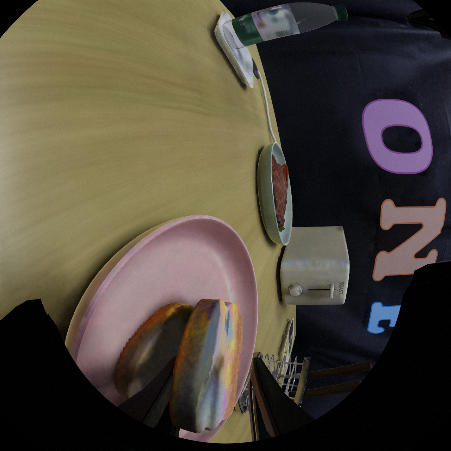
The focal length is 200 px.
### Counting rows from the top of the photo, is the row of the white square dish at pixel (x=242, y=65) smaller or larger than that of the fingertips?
The row number is smaller for the white square dish at pixel (x=242, y=65).

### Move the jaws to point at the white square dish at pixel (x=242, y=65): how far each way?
It needs 3.8cm to the right and 32.4cm up.

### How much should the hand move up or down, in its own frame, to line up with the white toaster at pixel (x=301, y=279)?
The up/down offset of the white toaster at pixel (x=301, y=279) from the tool axis, in the tool frame, is 11.3cm down.

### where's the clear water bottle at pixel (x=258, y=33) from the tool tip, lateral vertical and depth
To get to the clear water bottle at pixel (x=258, y=33): 6.0cm to the right, 35.1cm up and 22.6cm forward.

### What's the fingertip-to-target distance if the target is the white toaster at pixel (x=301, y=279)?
Roughly 35.5cm.

